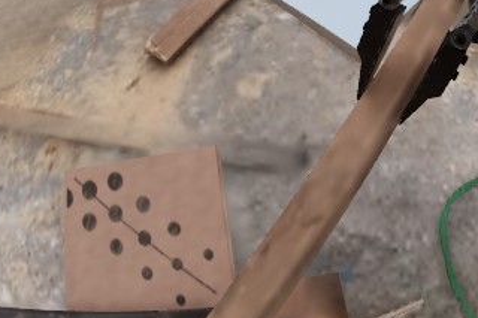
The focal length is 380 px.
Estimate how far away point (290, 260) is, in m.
0.170
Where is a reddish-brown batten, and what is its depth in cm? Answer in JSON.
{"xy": [202, 0], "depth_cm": 41.4}
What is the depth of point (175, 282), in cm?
21.1
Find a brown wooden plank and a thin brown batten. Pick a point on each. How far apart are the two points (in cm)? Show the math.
Brown wooden plank: pixel (182, 247), depth: about 22.0 cm
Thin brown batten: pixel (272, 257), depth: about 17.1 cm
Difference across the image: about 5.9 cm
Depth difference = 22.0 - 17.1 = 4.9 cm
Total distance = sqrt(difference across the image^2 + depth difference^2) = sqrt(5.9^2 + 4.9^2) = 7.7 cm
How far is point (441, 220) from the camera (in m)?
0.318
